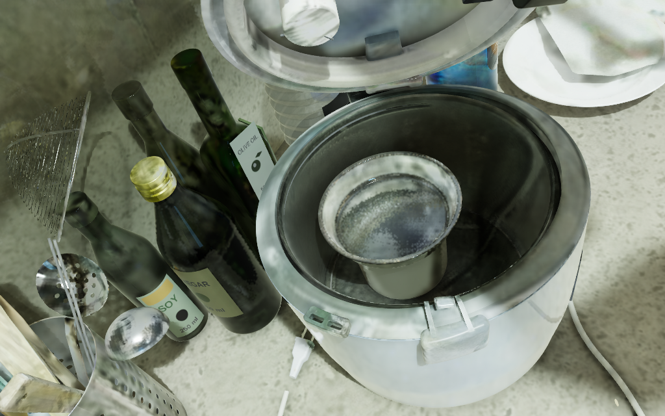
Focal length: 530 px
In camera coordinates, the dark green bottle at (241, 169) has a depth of 541 mm.
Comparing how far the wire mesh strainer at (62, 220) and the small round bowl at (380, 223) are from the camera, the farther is the small round bowl.
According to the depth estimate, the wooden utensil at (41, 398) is 365 mm from the camera.
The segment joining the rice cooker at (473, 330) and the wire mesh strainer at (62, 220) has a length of 318 mm.
